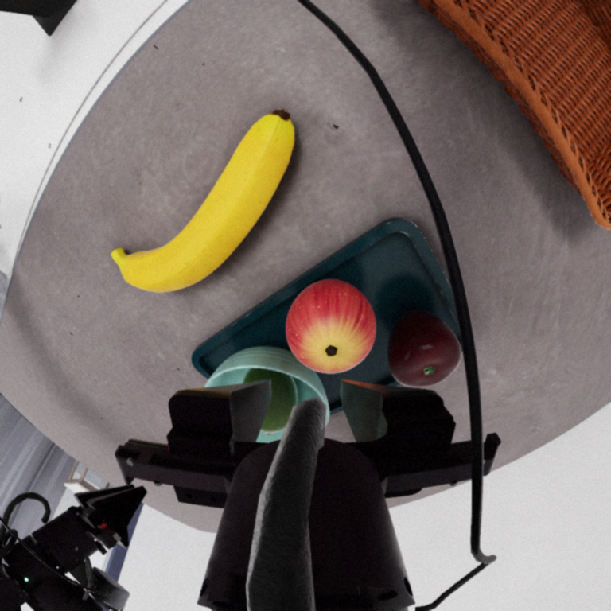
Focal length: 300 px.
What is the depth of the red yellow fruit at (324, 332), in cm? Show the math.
Physical size ≈ 6.7 cm
Opposite edges: (298, 359), (363, 294)
Apparent size = sqrt((363 - 298)^2 + (359 - 294)^2) = 92 px
Depth = focal length * physical size / apparent size = 300 * 6.7 / 92 = 21.8 cm
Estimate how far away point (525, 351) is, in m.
0.29
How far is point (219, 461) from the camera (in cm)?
11.2
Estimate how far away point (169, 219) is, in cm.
23.9
